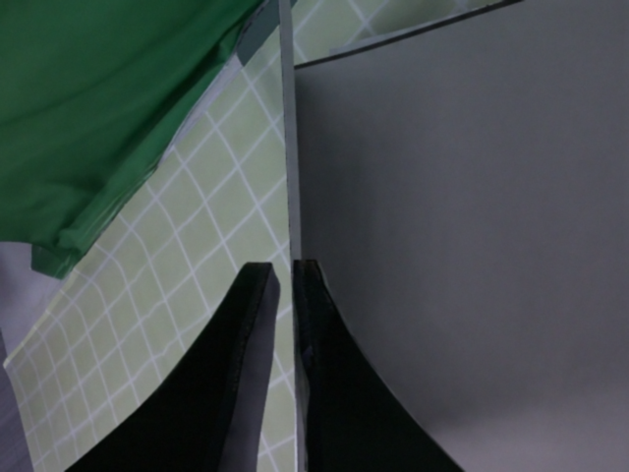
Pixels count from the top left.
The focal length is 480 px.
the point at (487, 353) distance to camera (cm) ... 22.4
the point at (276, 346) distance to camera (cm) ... 35.6
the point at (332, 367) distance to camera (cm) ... 8.1
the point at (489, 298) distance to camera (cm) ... 22.3
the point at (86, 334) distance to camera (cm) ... 52.5
